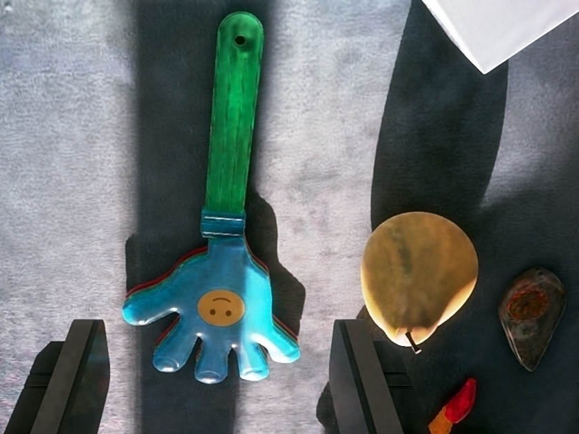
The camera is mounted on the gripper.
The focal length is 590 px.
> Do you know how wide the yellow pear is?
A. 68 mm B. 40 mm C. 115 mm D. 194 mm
A
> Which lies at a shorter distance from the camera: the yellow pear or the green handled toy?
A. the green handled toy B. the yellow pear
B
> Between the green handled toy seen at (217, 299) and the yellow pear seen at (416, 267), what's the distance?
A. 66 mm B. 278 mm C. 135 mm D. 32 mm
C
